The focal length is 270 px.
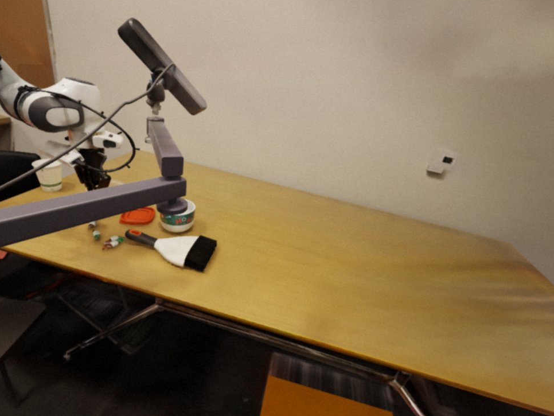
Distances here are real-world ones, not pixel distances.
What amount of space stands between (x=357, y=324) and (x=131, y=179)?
1.13 meters

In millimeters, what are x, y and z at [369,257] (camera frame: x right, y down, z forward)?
(368, 194, 1068)

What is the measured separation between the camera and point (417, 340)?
30.14 inches

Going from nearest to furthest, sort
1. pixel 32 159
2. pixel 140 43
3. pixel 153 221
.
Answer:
1. pixel 140 43
2. pixel 153 221
3. pixel 32 159

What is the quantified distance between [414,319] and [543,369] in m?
0.35

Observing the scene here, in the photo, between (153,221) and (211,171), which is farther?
(211,171)

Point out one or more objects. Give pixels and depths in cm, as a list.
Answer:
- white hand brush (187, 252): 85.2 cm

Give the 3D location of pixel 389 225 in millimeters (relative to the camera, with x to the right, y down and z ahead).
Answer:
(564, 86, 1334)

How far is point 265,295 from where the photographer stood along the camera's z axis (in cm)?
80.4

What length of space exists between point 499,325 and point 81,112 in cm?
138.9

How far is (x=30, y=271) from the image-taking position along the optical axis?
1.04 metres

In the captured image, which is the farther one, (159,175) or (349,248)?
(159,175)

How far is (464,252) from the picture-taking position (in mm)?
1245

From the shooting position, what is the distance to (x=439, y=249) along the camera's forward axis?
1219 mm

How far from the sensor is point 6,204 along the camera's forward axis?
0.94 meters

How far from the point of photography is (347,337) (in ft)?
2.40

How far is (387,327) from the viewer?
0.79 meters

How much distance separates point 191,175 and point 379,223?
100.1 cm
